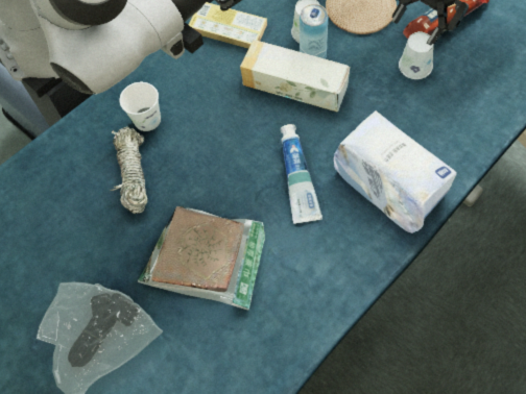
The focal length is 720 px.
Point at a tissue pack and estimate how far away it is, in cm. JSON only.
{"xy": [368, 165], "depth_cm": 130.0}
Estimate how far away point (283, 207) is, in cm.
136.2
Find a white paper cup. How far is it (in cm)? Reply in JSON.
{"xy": [420, 69], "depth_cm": 149.1}
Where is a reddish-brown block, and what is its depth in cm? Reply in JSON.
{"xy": [210, 265], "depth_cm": 127.6}
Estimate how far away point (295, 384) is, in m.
1.21
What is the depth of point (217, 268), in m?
1.27
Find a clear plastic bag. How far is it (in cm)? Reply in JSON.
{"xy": [91, 322], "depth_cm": 121.7}
